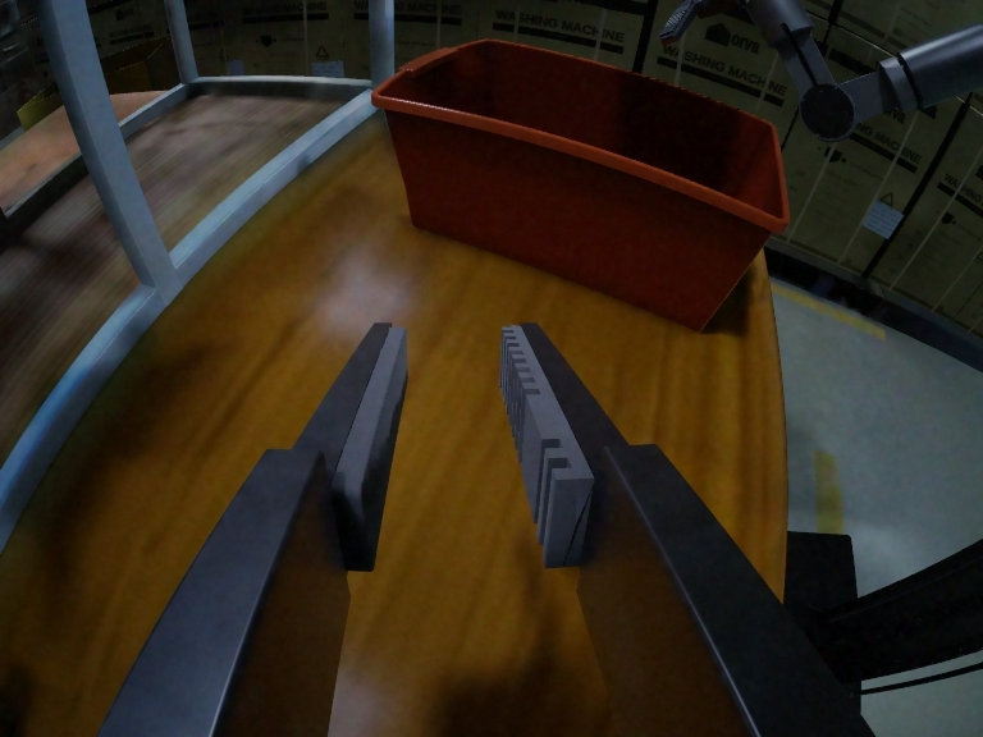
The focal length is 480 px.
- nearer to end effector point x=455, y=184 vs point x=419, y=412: point x=419, y=412
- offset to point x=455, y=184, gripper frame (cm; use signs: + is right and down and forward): (0.3, -3.6, 31.1)
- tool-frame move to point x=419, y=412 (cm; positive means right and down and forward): (-2.5, 11.1, 20.0)
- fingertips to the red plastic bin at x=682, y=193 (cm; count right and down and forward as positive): (15.1, -3.5, 20.9)
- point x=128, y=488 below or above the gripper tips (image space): below
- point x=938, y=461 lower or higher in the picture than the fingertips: lower
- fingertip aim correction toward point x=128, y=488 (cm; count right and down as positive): (-23.2, 13.9)
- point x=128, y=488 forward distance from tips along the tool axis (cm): 14.3
